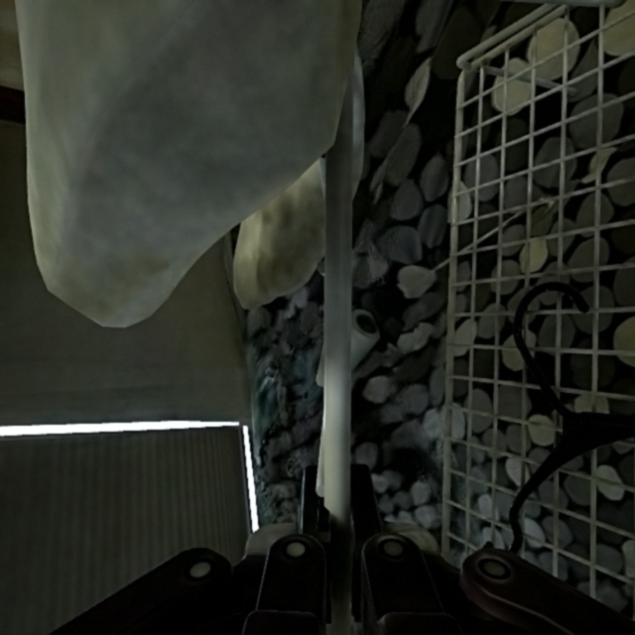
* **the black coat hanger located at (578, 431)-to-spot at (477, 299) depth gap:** 288 millimeters
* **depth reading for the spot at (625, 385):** 439 millimeters
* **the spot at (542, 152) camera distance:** 545 millimeters
